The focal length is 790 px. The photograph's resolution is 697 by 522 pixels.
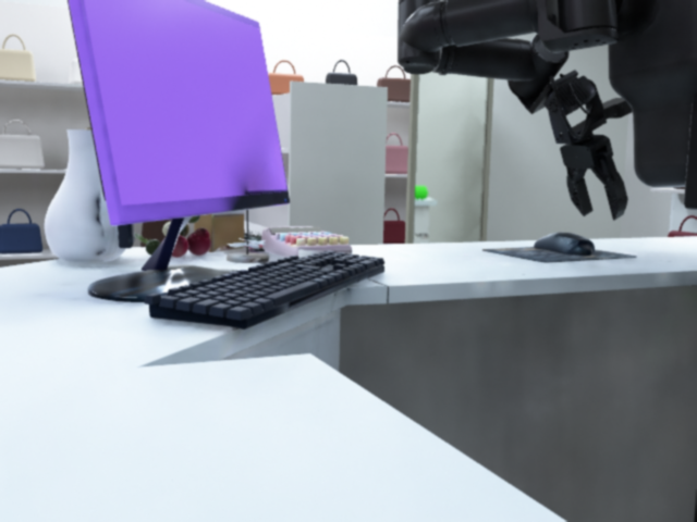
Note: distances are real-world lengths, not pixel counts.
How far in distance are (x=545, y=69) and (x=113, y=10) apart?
0.866m

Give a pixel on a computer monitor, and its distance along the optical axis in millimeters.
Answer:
(170, 141), 921 millimeters

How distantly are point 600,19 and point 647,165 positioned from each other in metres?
0.268

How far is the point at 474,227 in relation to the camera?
2.562 meters

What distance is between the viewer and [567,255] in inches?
57.57

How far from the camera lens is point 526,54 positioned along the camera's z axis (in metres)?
1.447

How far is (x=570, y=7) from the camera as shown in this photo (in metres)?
1.204

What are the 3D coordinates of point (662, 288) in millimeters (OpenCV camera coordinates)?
(745, 66, 1863)

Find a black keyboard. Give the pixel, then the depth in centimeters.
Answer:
(208, 300), 81.0 centimeters

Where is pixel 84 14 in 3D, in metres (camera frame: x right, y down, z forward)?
(-0.269, -0.252, 0.801)

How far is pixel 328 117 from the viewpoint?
299.4 centimetres

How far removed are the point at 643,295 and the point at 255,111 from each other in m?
1.117

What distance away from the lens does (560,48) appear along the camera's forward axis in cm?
124.0

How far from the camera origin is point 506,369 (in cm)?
171.0

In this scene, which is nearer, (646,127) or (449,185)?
(646,127)

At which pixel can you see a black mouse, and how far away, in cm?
(573, 241), 146.0 cm

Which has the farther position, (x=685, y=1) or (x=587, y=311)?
(x=587, y=311)

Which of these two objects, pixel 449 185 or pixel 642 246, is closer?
pixel 642 246

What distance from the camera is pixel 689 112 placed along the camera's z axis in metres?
1.235

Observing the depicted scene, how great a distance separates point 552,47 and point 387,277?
17.95 inches

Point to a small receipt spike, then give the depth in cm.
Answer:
(247, 257), 127.0 cm
